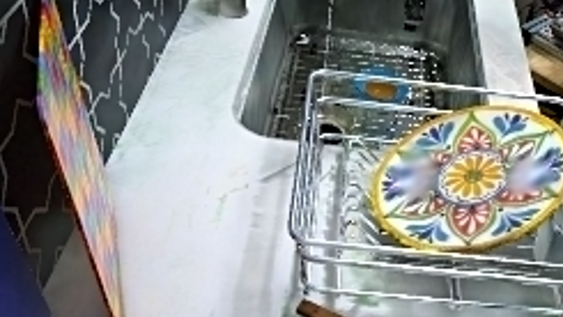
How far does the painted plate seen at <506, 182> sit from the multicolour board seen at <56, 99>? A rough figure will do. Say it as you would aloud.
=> Fifty-two centimetres.
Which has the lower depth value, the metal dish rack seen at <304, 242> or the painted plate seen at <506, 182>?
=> The metal dish rack.
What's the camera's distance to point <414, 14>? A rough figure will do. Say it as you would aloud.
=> One hundred sixteen centimetres.
